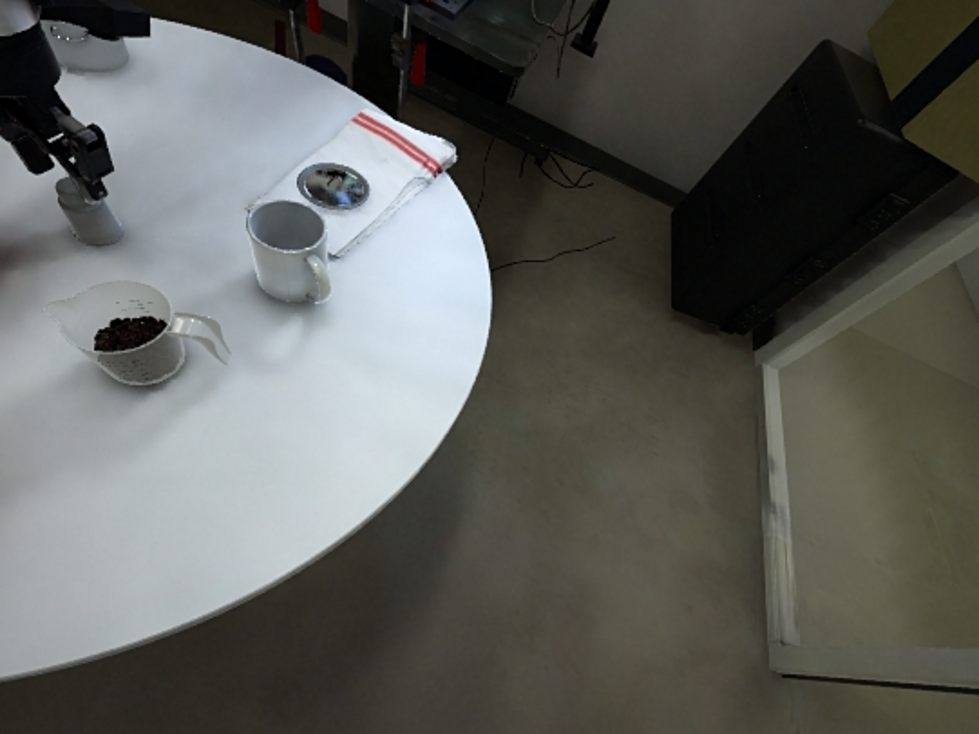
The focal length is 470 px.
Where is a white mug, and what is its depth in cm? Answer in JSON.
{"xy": [277, 255], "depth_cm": 52.4}
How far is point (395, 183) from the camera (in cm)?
75.1
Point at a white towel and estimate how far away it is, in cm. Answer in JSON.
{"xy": [362, 141], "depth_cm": 76.1}
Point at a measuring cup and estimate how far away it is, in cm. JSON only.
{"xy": [129, 369], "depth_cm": 45.3}
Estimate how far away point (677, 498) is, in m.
1.52
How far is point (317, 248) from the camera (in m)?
0.54
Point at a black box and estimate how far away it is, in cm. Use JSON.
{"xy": [789, 235], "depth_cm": 149.4}
